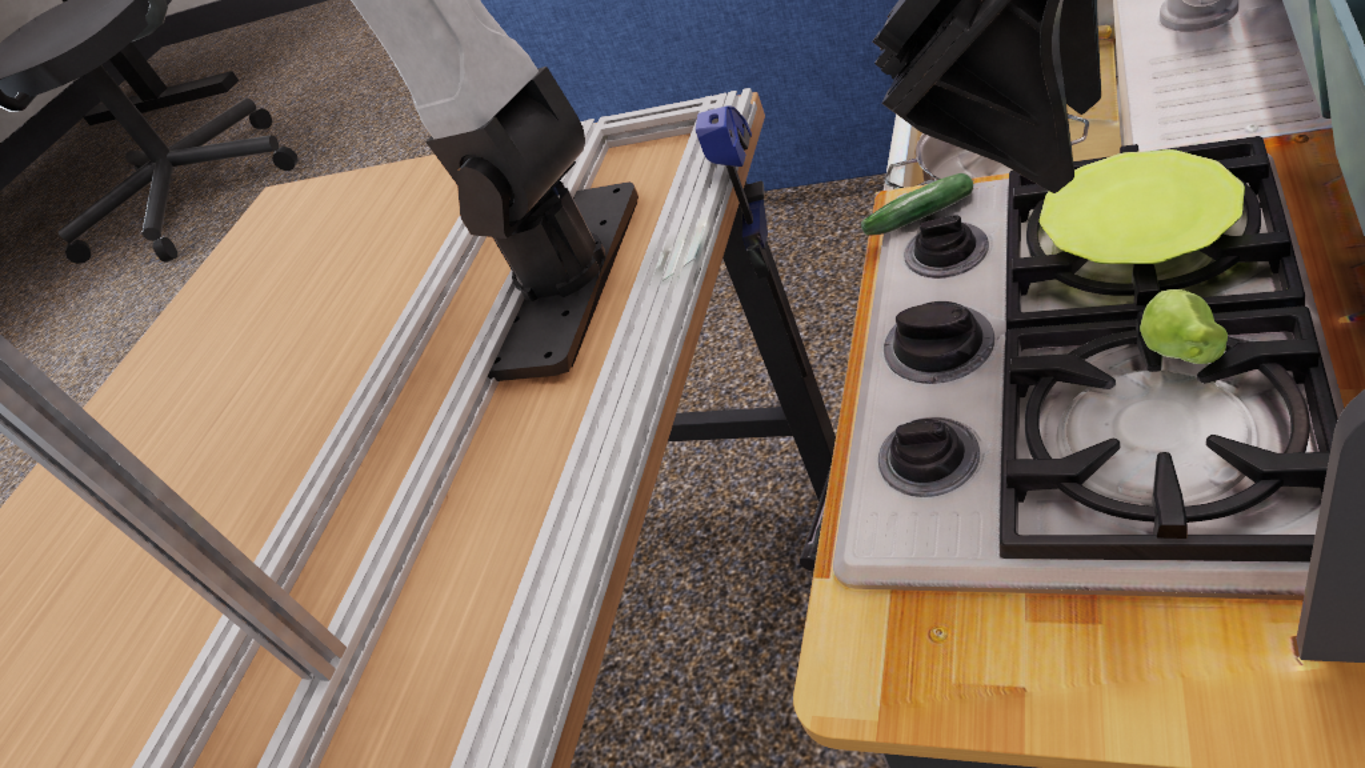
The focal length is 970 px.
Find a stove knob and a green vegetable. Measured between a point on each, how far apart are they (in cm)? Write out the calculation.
Stove knob: at (912, 446), depth ≈ 46.9 cm
Green vegetable: at (1187, 314), depth ≈ 42.9 cm
Difference across the image ≈ 12.7 cm
Depth difference = 46.9 − 42.9 = 4.0 cm
Total distance = √(difference across the image² + depth difference²) = √(12.7² + 4.0²) = 13.3 cm
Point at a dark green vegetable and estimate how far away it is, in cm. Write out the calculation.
Location: (947, 191)
Opposite edges: (861, 229), (972, 180)
Size in pixels = √((972 − 861)² + (229 − 180)²) = 121 px
Physical size ≈ 7.4 cm
Distance = focal length × physical size / size in pixels = 970 × 7.4 / 121 = 59.3 cm
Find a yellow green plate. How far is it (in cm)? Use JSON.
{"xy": [1181, 210], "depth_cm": 50.7}
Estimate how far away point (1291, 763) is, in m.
0.348
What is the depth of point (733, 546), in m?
1.171
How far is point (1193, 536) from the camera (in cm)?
39.5
